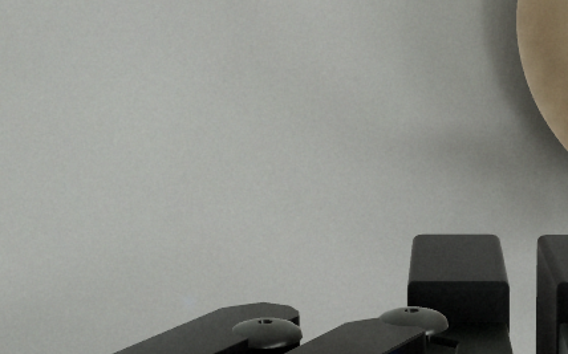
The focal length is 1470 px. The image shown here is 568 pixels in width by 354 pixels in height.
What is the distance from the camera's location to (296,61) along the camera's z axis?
225 mm

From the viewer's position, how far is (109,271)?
0.21 m

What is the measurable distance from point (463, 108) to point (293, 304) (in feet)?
0.13

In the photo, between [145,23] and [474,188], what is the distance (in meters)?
0.06

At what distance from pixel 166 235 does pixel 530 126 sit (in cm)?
5.8

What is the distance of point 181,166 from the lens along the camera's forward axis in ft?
0.72

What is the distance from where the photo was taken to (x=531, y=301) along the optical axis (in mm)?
218

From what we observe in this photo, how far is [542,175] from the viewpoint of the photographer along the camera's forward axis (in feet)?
0.73

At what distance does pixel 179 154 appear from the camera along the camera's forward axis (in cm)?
22.0

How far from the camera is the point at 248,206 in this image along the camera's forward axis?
0.22 metres

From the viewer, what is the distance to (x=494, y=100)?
0.739ft

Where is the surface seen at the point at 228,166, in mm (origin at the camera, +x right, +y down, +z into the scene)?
(-8, -2, 220)

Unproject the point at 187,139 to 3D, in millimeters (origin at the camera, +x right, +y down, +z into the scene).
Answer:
(-14, -6, 221)

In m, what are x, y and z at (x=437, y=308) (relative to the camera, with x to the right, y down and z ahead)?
(0.012, 0.010, 0.111)

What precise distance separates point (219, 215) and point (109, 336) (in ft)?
0.08

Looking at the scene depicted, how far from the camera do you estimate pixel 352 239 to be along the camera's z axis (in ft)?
0.72
